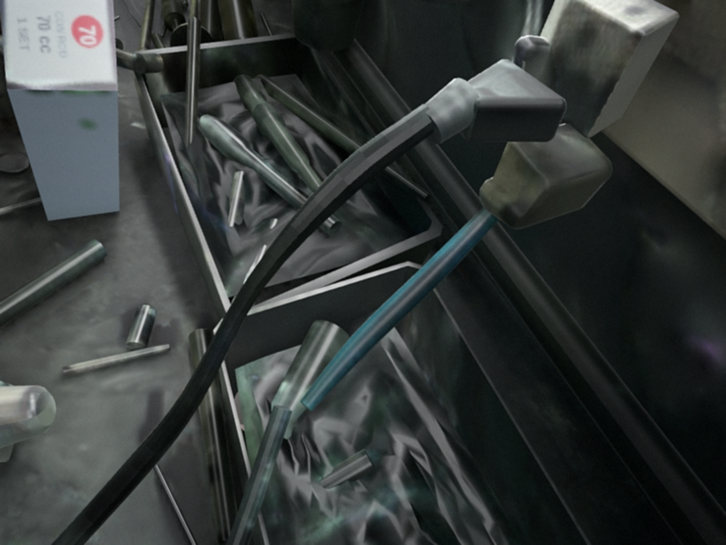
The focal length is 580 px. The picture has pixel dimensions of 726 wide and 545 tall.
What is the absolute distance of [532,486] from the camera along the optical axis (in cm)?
23.2

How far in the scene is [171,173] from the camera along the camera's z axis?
1.115 ft

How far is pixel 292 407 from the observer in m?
0.255

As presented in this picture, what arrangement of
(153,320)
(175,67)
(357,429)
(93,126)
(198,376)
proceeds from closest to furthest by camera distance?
1. (198,376)
2. (357,429)
3. (93,126)
4. (153,320)
5. (175,67)

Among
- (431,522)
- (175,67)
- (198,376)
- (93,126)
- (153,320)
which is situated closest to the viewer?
(198,376)

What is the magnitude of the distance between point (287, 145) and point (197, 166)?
6.2 centimetres

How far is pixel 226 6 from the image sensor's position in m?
0.501

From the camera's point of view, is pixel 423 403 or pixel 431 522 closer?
pixel 431 522

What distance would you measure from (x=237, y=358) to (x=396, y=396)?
8.1cm

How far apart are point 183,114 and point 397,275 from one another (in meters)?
0.207

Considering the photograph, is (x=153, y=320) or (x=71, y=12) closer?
(x=71, y=12)

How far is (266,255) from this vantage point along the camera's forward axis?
0.595ft

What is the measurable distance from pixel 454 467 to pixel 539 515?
0.122ft

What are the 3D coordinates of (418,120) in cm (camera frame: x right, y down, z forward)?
(1.7, -4.6, 17.5)

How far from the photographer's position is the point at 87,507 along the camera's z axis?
21.3cm

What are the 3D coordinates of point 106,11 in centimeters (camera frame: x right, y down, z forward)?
(-11.9, -12.1, 26.8)

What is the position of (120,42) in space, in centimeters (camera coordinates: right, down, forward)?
(-20.4, -19.3, 48.6)

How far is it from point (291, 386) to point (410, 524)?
0.252ft

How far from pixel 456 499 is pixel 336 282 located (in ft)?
0.412

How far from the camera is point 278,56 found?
441 mm

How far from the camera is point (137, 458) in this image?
0.210 metres

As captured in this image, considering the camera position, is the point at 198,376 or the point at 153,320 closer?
the point at 198,376

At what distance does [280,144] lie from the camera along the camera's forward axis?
364 mm
